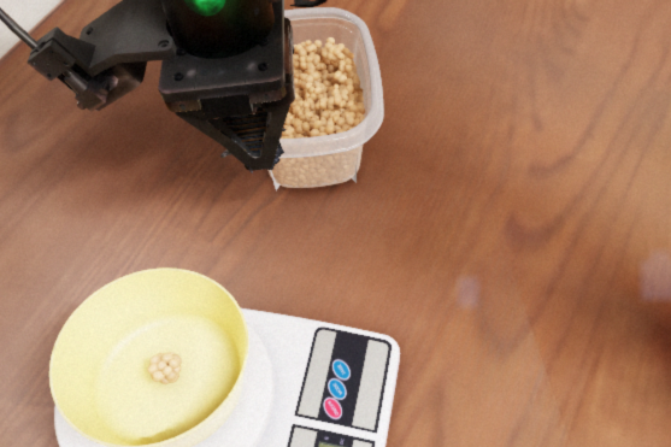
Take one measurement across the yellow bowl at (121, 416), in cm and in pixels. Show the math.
Actual size ≈ 11.7 cm
Edge pixels: (54, 343), (244, 373)
Apparent size = √((244 - 54)² + (373 - 343)²) = 192 px
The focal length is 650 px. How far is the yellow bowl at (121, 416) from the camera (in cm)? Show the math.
Distance from the camera = focal length × actual size / apparent size = 650 × 11.7 / 192 = 39.6 cm
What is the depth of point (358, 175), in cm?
56.6
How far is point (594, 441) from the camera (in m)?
0.44
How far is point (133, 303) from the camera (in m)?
0.43
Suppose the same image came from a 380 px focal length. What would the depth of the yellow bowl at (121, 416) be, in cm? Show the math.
Distance from the camera = focal length × actual size / apparent size = 380 × 11.7 / 192 = 23.2 cm
